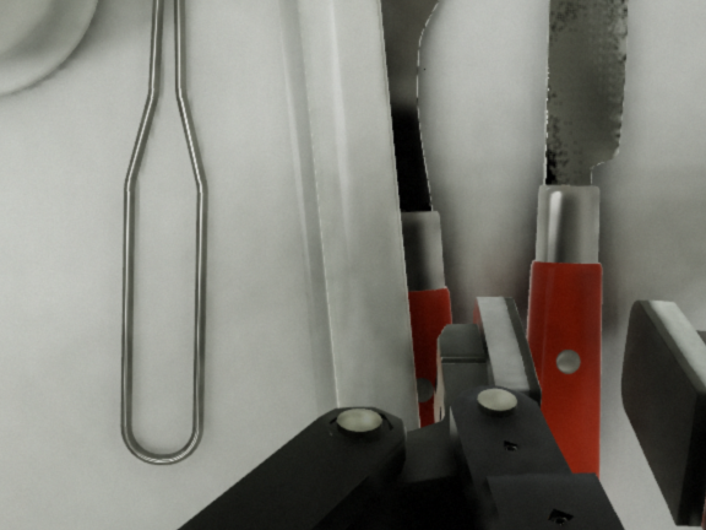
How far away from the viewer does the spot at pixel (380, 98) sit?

158 mm.

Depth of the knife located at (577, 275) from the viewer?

181 mm.

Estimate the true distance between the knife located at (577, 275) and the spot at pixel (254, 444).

72 mm.

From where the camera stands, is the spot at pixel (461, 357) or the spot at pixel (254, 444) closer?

The spot at pixel (461, 357).

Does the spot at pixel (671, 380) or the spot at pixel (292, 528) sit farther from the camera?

The spot at pixel (671, 380).

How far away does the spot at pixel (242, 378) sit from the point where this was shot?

187 mm.

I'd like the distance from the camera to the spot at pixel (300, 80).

181 mm.

